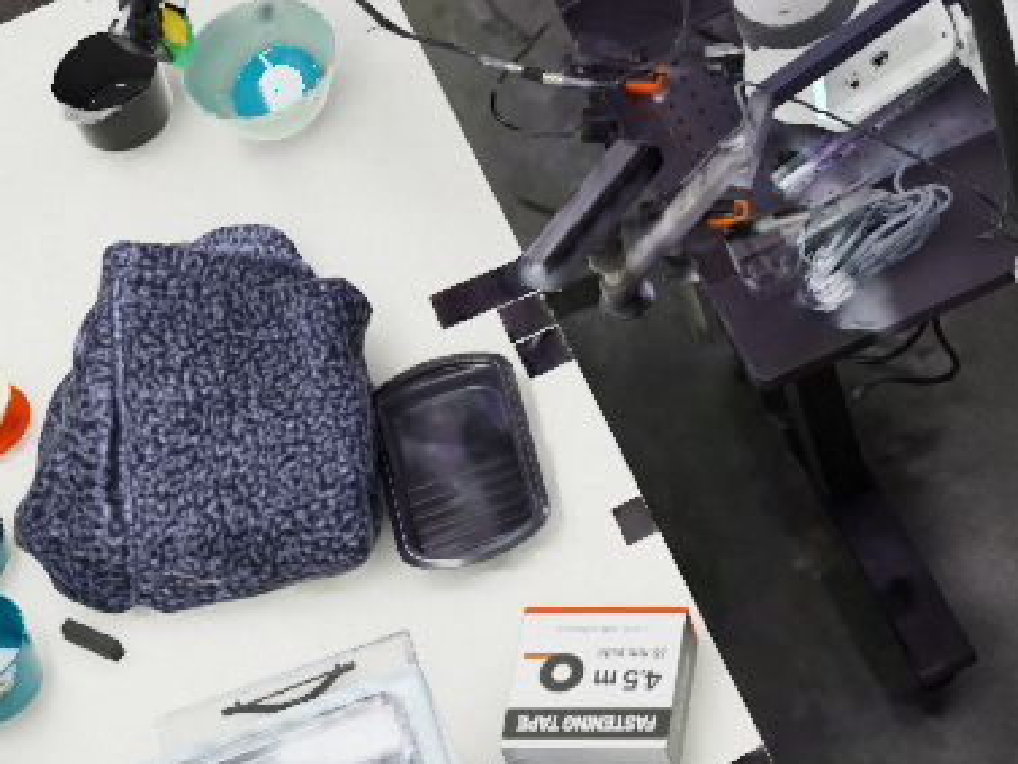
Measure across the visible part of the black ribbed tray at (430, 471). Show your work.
True span ≈ 15.5 cm
Edges: (380, 479), (534, 441)
Apparent span = √((534 − 380)² + (479 − 441)²) = 159 px
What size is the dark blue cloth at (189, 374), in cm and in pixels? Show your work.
True span ≈ 37.2 cm
Edges: (182, 240), (203, 606)
Apparent span = √((203 − 182)² + (606 − 240)²) = 367 px
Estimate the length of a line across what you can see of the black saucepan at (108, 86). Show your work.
True span ≈ 13.1 cm
Edges: (70, 48), (156, 134)
Apparent span = √((156 − 70)² + (134 − 48)²) = 122 px
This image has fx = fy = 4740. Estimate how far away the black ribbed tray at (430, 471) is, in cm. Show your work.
Distance from the camera = focal length × true span ÷ apparent span = 4740 × 15.5 ÷ 159 = 462.1 cm
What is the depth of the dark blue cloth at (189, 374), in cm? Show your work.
Distance from the camera = focal length × true span ÷ apparent span = 4740 × 37.2 ÷ 367 = 480.5 cm
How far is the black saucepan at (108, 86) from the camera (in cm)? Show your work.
Distance from the camera = focal length × true span ÷ apparent span = 4740 × 13.1 ÷ 122 = 509.0 cm
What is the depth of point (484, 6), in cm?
612.5
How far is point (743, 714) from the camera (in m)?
4.45
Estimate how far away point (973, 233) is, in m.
4.84
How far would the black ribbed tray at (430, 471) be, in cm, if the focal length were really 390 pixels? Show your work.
Distance from the camera = focal length × true span ÷ apparent span = 390 × 15.5 ÷ 159 = 38.0 cm
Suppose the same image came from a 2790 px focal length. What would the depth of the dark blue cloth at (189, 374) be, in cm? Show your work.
Distance from the camera = focal length × true span ÷ apparent span = 2790 × 37.2 ÷ 367 = 282.8 cm
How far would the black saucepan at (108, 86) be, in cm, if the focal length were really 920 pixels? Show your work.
Distance from the camera = focal length × true span ÷ apparent span = 920 × 13.1 ÷ 122 = 98.8 cm
